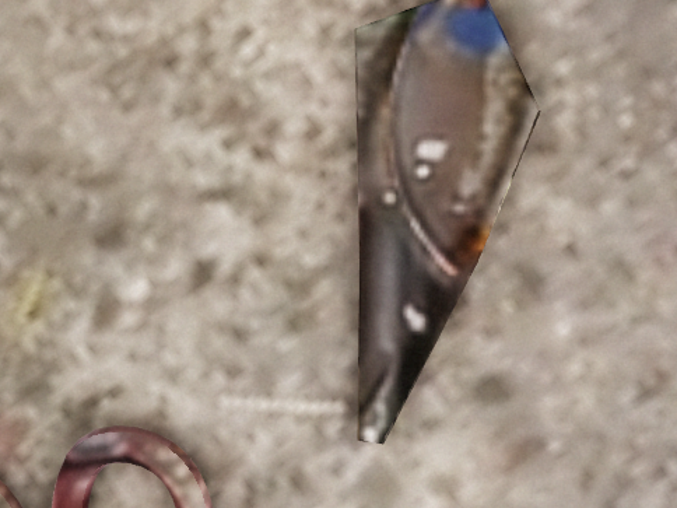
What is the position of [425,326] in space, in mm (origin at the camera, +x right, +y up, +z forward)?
(22, -18, 346)

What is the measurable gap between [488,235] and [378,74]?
0.049 metres

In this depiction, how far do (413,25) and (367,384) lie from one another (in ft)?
0.301

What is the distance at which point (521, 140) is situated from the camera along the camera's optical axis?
1.106 ft

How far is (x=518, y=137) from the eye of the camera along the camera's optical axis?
337mm

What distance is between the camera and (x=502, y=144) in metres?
0.338

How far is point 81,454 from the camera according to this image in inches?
14.04

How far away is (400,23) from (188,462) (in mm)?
126

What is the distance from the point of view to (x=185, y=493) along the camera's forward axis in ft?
1.164

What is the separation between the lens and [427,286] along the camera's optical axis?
344mm

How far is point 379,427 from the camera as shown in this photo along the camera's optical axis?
0.350 metres

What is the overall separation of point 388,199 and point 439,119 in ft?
0.078

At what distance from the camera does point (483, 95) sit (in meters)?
0.337

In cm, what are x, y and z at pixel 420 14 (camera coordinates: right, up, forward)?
(2.0, 5.9, 33.7)

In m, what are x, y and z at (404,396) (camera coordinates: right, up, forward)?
(0.017, -0.037, 0.348)

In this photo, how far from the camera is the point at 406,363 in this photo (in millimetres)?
347
